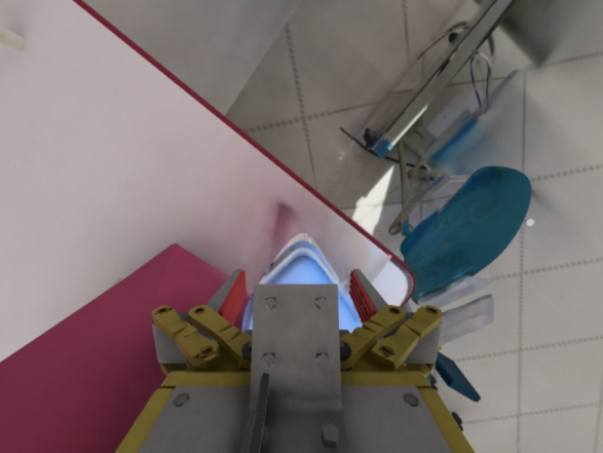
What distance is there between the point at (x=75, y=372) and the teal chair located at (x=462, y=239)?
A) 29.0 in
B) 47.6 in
A
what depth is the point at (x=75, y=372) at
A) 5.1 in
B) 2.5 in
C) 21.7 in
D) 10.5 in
A
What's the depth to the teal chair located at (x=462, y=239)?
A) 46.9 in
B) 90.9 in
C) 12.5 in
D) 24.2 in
D
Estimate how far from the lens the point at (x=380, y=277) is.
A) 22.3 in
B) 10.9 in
B
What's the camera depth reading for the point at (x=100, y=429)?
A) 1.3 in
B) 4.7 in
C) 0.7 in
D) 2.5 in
B
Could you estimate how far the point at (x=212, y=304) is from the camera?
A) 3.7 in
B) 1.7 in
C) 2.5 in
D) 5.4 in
D
